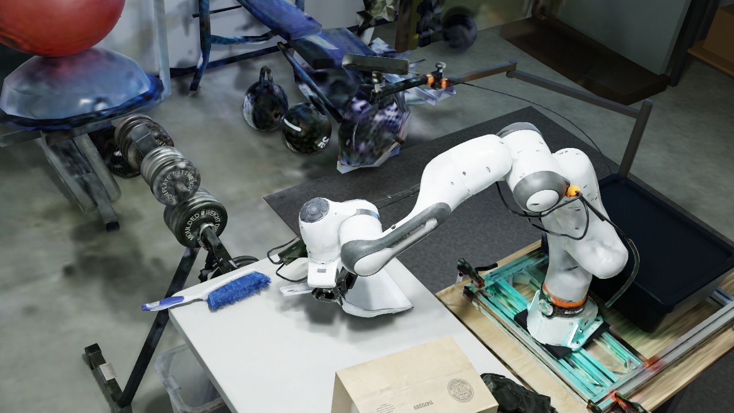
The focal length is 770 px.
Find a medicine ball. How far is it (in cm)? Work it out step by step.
Pixel: (313, 131)
Edges: (285, 114), (326, 145)
Span in pixels = √((326 - 285)² + (145 - 114)²) = 51 px
Physical span ≈ 25.9 cm
Depth = focal length · physical span / span in pixels = 770 · 25.9 / 51 = 391.0 cm
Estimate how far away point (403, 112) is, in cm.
359.5
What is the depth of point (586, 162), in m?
1.66
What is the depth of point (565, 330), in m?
2.02
